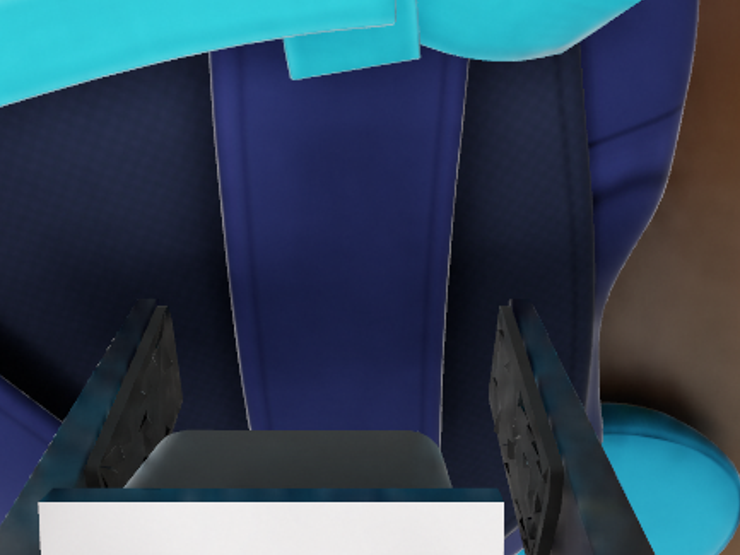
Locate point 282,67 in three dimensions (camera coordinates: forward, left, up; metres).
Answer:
(0.131, 0.016, 0.038)

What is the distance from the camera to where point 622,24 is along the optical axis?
0.150 meters

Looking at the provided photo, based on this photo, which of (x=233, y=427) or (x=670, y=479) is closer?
(x=233, y=427)

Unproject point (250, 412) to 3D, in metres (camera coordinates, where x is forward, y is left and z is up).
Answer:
(0.176, 0.029, -0.033)

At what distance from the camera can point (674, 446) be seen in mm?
237

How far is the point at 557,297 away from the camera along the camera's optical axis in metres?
0.182

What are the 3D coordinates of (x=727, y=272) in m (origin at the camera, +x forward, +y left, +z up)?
(0.226, -0.111, 0.002)

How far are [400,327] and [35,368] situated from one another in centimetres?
9.0

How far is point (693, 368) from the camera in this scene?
0.806ft

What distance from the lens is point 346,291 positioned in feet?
0.522

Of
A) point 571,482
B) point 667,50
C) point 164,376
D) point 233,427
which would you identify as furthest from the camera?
point 233,427

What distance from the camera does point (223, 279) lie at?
0.167 metres

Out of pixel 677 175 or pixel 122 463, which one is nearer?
pixel 122 463

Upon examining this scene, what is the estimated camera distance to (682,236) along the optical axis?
21.9cm

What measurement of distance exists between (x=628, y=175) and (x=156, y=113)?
0.107 m

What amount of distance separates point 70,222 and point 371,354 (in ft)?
0.238

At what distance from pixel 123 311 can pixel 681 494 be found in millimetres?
188

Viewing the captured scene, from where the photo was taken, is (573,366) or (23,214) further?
(573,366)

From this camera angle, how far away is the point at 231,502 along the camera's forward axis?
42mm

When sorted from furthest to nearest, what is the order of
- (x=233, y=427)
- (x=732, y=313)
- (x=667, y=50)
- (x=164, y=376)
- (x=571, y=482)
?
(x=732, y=313) > (x=233, y=427) > (x=667, y=50) > (x=164, y=376) > (x=571, y=482)

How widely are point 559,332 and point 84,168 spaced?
0.395 ft

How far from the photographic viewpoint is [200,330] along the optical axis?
0.574 ft

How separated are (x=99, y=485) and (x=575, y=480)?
0.219 feet
